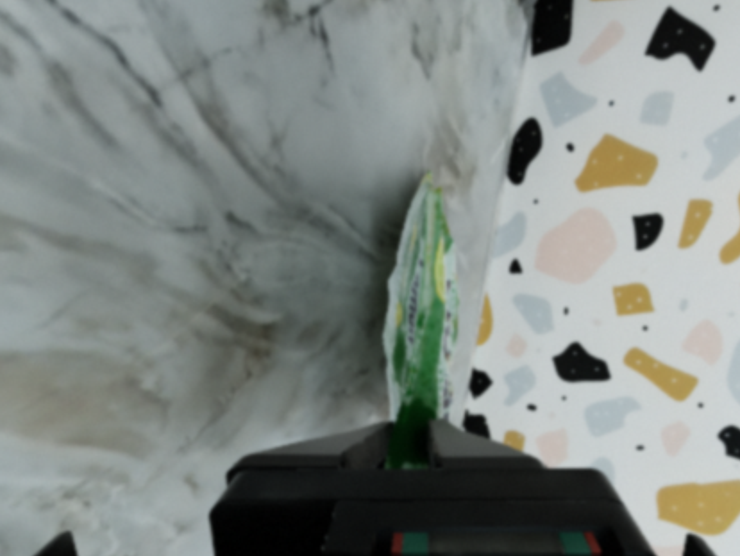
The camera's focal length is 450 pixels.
the spot at column 601, row 185 depth ... 319 mm
the spot at column 697, row 303 depth from viewpoint ... 277 mm
distance from camera to the spot at column 177, row 547 ... 178 mm
est. distance the spot at column 336, row 197 to the green snack bag at pixel column 422, row 399 ... 110 mm
